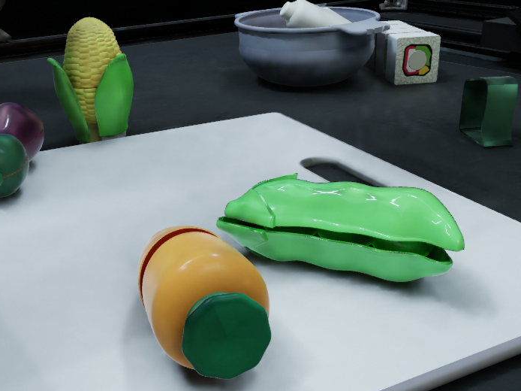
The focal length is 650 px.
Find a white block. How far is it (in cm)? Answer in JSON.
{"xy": [423, 59], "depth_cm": 52.9}
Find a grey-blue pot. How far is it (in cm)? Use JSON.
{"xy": [341, 60], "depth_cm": 50.5}
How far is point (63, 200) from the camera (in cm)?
32.2
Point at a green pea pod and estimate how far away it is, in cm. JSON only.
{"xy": [399, 266], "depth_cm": 22.4}
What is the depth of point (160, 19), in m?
0.797
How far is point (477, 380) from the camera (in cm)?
19.6
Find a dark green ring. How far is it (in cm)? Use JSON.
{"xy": [497, 107], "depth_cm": 38.0}
